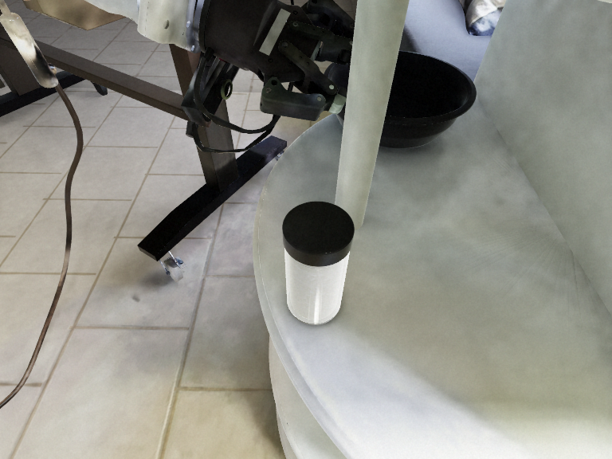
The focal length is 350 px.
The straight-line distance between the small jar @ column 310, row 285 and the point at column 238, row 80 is 180.5 centimetres.
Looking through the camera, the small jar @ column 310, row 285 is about 22.3 centimetres away.
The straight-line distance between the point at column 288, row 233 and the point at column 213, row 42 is 22.2 centimetres.
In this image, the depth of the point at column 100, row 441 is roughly 73.6 centimetres.
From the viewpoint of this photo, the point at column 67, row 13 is 53.2 centimetres away.
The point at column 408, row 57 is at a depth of 47.2 centimetres.
